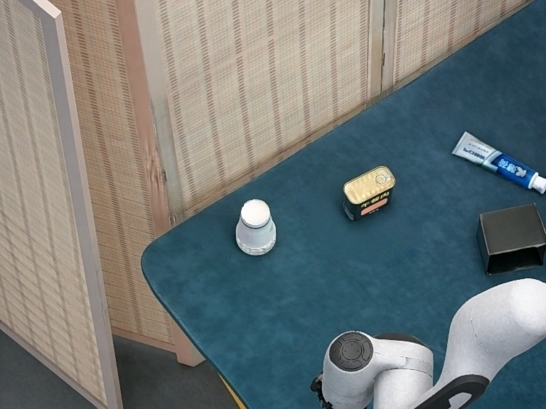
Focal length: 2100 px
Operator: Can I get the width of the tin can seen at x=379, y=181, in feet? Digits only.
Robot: 0.4
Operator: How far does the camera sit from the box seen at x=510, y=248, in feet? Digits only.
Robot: 12.5
